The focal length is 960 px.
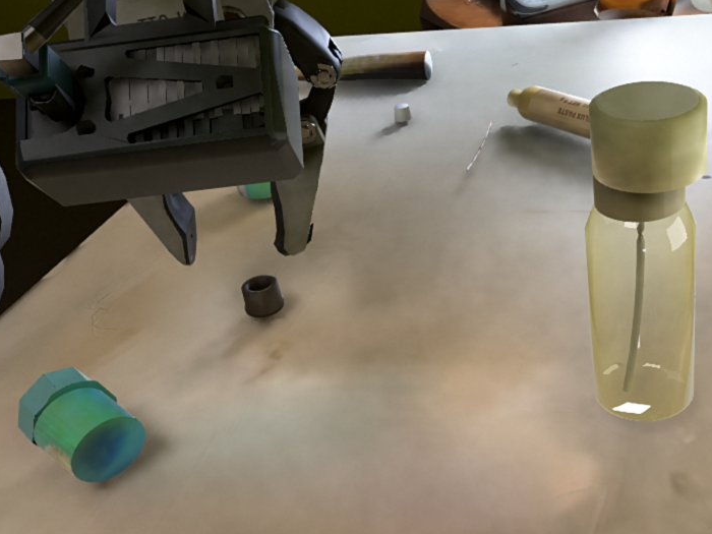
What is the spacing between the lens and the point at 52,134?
233 millimetres

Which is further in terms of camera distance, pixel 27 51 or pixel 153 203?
pixel 153 203

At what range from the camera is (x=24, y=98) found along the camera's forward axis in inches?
9.31

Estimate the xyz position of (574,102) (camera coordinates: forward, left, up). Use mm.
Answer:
(473, -109, 82)

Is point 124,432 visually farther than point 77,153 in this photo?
Yes

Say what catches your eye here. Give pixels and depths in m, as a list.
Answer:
- bottle cap (657, 151): 0.244 m
- beige flux syringe (541, 107): 0.487 m
- translucent spray bottle (638, 255): 0.262 m
- tapered tube (415, 69): 0.588 m

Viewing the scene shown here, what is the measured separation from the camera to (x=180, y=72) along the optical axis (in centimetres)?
23.0

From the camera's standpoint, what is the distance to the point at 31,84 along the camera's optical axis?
0.727ft

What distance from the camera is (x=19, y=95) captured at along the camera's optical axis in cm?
23.3

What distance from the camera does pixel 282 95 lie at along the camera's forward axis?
0.23m

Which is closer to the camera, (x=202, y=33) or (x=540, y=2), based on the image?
(x=202, y=33)

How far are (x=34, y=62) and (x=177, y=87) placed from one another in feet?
0.11

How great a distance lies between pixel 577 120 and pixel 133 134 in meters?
0.29

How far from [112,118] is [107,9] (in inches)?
1.21

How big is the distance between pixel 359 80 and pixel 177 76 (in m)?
0.39

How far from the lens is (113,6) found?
246 millimetres

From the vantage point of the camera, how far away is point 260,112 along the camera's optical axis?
0.23 metres

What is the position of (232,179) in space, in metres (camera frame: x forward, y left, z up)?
(0.242, 0.031, 0.022)
